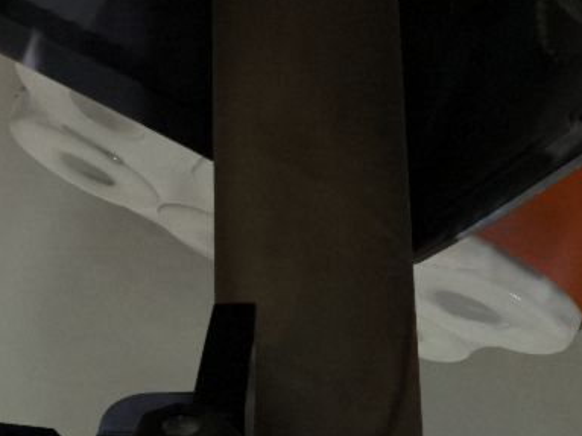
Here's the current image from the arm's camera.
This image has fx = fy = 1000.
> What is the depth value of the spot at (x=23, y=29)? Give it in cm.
Close to 26.0 centimeters.
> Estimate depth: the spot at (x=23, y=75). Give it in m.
Close to 0.478 meters.
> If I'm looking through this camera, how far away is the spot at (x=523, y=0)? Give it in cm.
It's about 26.7 centimeters away.
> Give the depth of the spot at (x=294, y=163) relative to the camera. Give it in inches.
Maybe 8.6 inches.
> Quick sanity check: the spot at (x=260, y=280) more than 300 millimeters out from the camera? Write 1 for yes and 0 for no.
0
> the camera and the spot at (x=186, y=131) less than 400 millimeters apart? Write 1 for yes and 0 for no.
1
